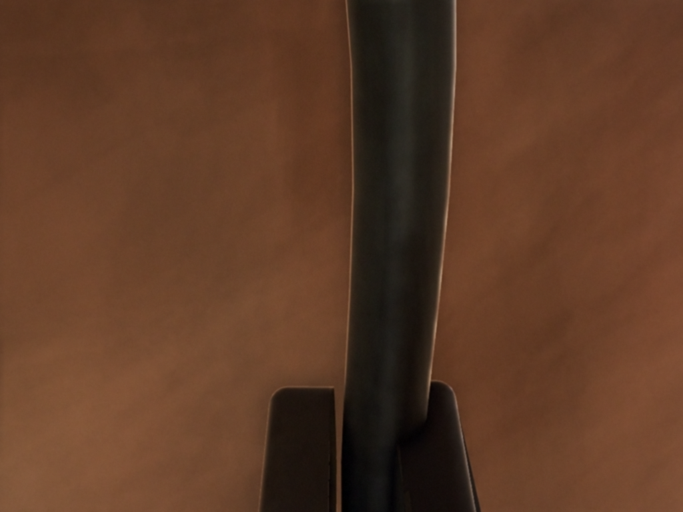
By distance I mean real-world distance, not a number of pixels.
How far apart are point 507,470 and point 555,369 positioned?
0.03 m

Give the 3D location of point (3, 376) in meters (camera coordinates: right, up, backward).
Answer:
(-0.041, -0.014, -0.097)

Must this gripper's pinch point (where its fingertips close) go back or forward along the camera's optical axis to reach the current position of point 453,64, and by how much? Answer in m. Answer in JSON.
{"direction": "back", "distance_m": 0.029}

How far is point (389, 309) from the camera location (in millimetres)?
69

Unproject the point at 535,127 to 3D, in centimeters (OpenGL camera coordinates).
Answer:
(3.1, 2.1, -13.0)

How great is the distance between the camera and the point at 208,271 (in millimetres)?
107

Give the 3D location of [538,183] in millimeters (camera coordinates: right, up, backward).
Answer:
(33, 12, -137)

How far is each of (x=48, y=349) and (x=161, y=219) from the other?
0.069ft

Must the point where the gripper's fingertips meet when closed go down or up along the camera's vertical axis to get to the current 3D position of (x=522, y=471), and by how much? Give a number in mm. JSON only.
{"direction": "down", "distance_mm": 24}

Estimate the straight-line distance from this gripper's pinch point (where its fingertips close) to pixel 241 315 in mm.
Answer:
32

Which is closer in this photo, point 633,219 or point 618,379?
point 633,219

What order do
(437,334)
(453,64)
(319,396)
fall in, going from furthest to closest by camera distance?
(437,334) → (319,396) → (453,64)

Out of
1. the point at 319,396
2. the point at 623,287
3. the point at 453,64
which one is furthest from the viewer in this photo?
the point at 623,287

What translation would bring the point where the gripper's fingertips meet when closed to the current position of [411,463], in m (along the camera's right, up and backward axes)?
(0.004, 0.004, 0.017)

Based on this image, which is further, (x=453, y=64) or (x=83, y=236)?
(x=83, y=236)

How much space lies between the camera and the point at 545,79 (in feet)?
0.42

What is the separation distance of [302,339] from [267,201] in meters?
0.03

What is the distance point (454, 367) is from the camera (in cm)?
14.5

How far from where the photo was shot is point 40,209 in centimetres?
9.1

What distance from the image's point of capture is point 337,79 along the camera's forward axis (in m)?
0.10

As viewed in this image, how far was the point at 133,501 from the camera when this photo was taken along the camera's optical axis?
117 millimetres

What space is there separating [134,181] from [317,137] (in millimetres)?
25

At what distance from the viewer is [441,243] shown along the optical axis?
68 mm

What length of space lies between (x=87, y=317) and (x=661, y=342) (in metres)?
0.14

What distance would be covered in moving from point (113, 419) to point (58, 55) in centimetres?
4.9

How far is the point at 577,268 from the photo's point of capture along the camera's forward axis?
154 mm

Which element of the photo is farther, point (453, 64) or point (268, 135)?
point (268, 135)
